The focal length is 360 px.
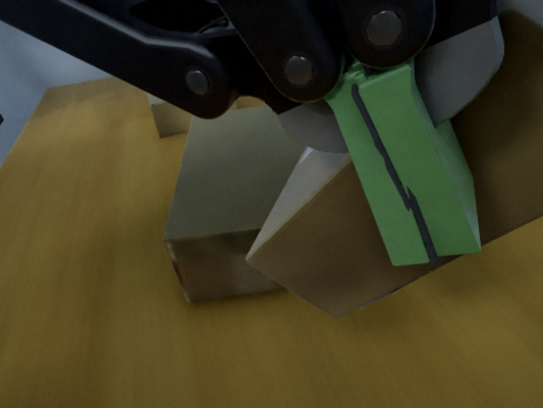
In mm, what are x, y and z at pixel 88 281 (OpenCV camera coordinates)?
(-153, 64, 293)

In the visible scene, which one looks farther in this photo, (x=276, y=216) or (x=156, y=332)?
(x=156, y=332)

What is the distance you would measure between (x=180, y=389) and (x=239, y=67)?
21.2 cm

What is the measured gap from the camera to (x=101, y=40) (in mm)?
64

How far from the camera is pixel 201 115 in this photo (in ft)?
0.222

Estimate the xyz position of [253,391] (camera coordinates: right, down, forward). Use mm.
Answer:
(-11, 112, 214)

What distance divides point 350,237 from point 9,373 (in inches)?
10.06

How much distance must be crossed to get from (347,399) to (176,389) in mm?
103

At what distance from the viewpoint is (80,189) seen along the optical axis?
0.407 metres

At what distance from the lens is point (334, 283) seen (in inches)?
4.90

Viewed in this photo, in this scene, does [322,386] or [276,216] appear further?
[322,386]

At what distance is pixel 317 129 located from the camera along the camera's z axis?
0.219ft

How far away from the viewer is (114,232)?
1.119ft

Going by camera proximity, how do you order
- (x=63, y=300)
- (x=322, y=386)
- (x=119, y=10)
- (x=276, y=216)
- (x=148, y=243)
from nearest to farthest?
(x=119, y=10), (x=276, y=216), (x=322, y=386), (x=63, y=300), (x=148, y=243)

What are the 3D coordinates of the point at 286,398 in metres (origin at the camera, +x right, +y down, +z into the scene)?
(0.009, 0.114, 0.210)

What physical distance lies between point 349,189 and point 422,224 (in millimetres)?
33

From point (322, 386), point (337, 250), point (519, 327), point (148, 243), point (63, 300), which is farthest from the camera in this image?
point (148, 243)

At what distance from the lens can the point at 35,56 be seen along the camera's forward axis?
27.57 inches

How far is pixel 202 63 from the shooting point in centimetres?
6.0

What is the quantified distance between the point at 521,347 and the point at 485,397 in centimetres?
4.5

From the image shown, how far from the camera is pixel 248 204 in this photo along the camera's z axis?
25.0 centimetres

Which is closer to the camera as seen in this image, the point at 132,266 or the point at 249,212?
the point at 249,212

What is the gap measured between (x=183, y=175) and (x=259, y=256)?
0.179 m
